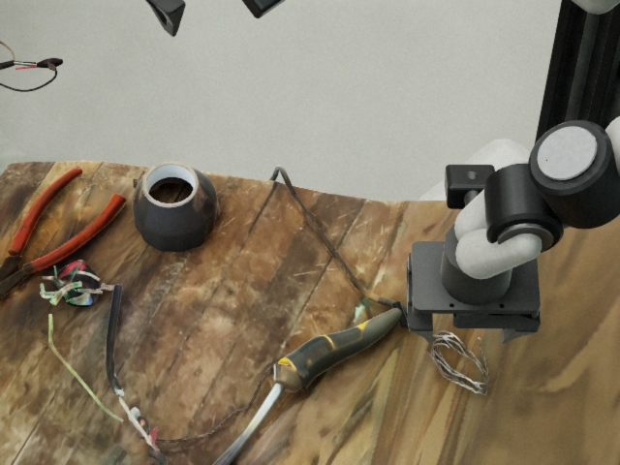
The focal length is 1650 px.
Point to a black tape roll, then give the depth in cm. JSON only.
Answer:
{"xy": [170, 232], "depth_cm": 152.7}

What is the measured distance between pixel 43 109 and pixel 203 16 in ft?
1.09

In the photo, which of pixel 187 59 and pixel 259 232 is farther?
pixel 187 59

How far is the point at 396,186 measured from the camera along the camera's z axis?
105.59 inches

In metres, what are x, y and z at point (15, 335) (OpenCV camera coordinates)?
(-0.267, 0.094, 1.499)

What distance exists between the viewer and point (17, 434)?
144.5 cm

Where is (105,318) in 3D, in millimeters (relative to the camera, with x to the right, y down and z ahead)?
(-187, 78, 1509)

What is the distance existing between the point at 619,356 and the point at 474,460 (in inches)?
6.69

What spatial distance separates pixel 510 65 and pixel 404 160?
0.27 m

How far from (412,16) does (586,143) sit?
1.72m

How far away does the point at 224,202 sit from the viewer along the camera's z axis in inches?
62.15

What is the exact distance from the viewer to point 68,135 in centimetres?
274.1

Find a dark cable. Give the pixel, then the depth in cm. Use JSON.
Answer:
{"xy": [377, 297], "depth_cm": 151.3}

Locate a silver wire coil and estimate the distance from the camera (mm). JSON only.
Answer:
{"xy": [432, 351], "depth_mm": 1483}

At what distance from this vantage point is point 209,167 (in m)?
2.70

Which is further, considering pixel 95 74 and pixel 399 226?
pixel 95 74

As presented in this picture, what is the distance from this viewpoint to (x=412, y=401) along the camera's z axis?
4.794 feet

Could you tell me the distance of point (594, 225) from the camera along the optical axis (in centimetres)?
121.9

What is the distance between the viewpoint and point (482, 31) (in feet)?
9.39

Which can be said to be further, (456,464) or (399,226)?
(399,226)

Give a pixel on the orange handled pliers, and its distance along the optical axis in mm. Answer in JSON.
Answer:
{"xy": [115, 201], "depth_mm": 1562}
